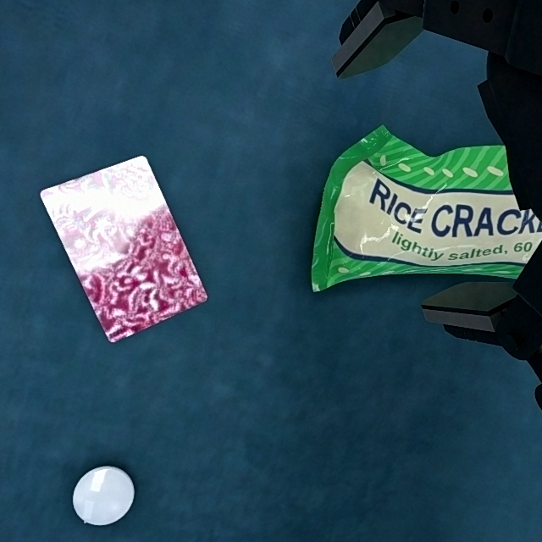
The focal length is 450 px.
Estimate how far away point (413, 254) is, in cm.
24.3
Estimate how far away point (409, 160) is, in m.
0.256
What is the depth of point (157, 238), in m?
0.238
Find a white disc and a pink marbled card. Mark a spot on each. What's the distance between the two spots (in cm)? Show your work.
White disc: at (109, 488), depth ~ 22.4 cm
Pink marbled card: at (126, 283), depth ~ 23.4 cm
Offset in the image plane ~ 10.2 cm
Depth offset = 23.4 - 22.4 = 1.0 cm
Distance = sqrt(offset in the image plane**2 + depth offset**2) = sqrt(10.2**2 + 1.0**2) = 10.2 cm
